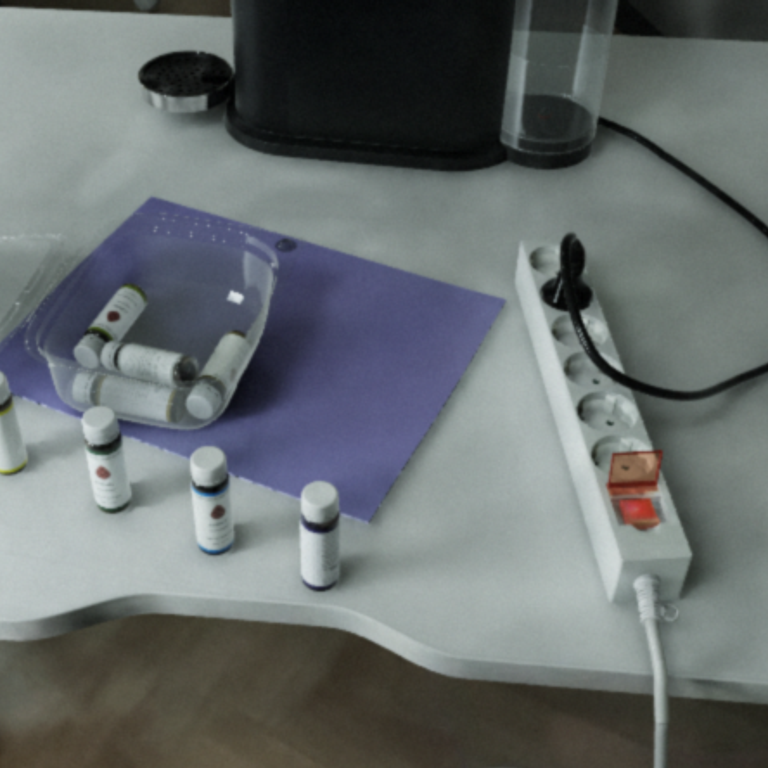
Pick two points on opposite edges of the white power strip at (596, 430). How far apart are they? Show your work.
Actual size ≈ 5.7 cm
Endpoints: (562, 441), (641, 418)
Size in the image = √((641 - 562)² + (441 - 418)²) = 82 px
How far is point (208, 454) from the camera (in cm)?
73.1
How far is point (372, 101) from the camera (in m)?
1.070
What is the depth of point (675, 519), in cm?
74.2
